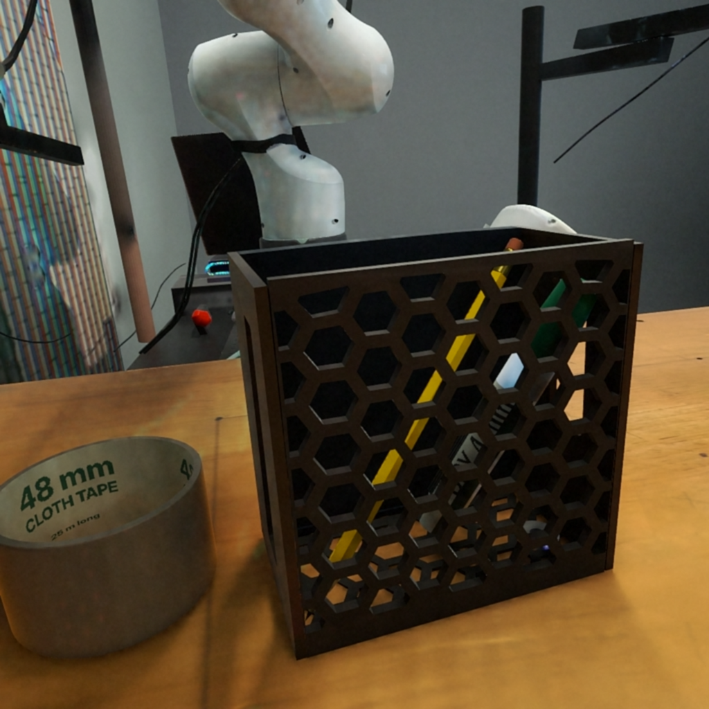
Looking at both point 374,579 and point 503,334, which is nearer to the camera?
point 374,579

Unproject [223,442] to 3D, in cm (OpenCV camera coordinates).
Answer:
(-8.6, 5.8, 37.0)

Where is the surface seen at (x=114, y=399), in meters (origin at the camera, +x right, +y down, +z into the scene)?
(-0.195, 0.036, 0.458)

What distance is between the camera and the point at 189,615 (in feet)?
0.734

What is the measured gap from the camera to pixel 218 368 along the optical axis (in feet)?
1.701

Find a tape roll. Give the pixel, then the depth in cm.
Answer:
(144, 531), 20.2 cm

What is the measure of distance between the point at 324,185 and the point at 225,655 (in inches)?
23.47

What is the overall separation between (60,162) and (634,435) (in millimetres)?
841

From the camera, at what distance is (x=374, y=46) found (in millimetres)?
646

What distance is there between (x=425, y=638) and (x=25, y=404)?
0.393m

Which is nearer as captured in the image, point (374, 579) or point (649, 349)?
point (374, 579)

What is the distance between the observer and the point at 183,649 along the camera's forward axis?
8.16 inches

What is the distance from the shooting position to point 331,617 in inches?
7.78

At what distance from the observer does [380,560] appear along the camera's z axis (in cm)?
24.5

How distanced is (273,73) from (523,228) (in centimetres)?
51.4

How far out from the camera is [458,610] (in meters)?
0.214

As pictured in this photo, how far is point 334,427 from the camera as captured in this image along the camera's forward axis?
0.582ft

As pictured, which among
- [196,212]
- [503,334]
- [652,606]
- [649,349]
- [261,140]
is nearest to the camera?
[652,606]
